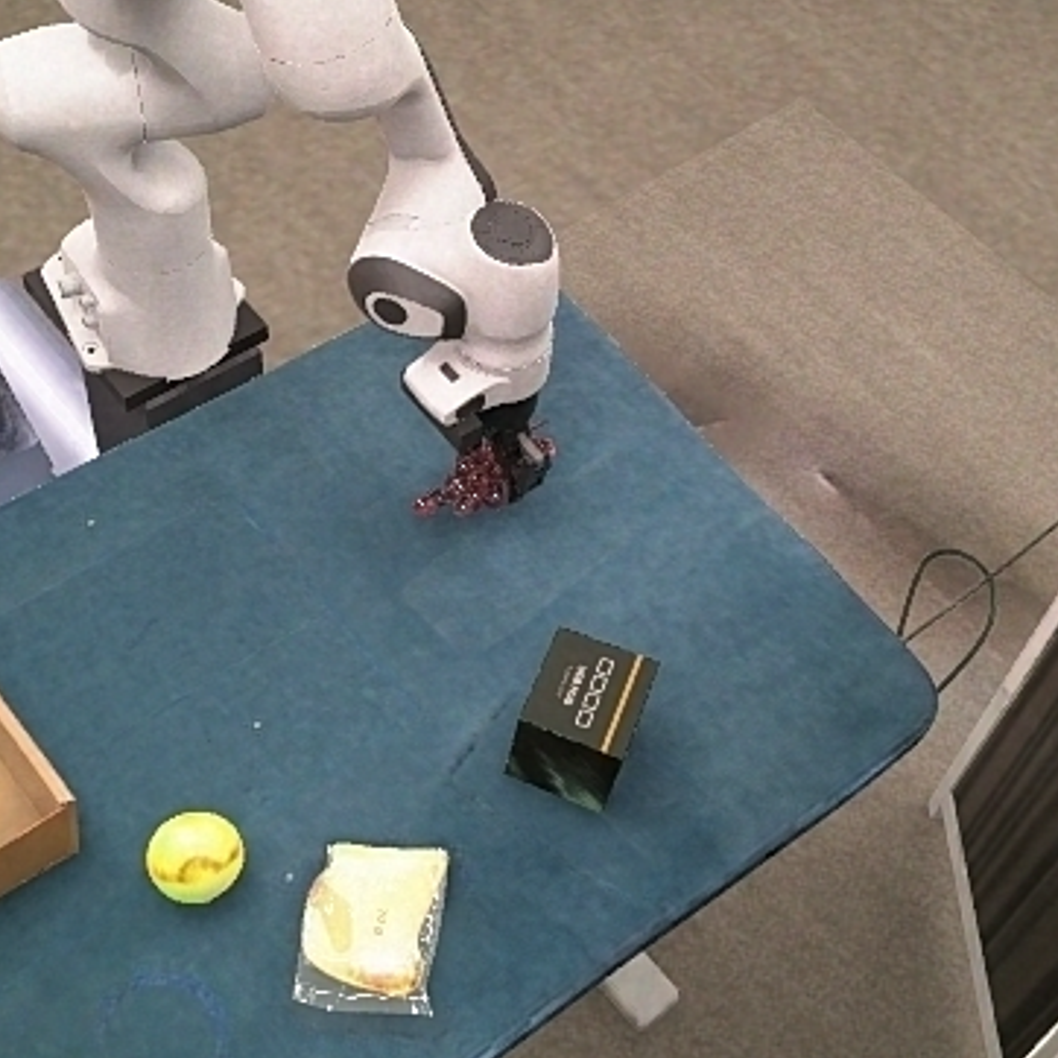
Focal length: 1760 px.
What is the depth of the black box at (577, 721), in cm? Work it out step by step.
Physical span ≈ 14.7 cm
Edge pixels: (551, 791), (608, 643)
Span in the image = sqrt((608 - 551)^2 + (791 - 643)^2) = 159 px
Distance from the camera = focal length * physical span / span in the image = 1760 * 14.7 / 159 = 162.7 cm
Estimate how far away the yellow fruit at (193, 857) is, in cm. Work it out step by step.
Physical span ≈ 7.4 cm
Edge pixels: (161, 890), (227, 824)
Span in the image = sqrt((227 - 161)^2 + (890 - 824)^2) = 93 px
Distance from the camera = focal length * physical span / span in the image = 1760 * 7.4 / 93 = 140.0 cm
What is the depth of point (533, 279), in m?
1.447
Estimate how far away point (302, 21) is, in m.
1.262
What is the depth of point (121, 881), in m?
1.480
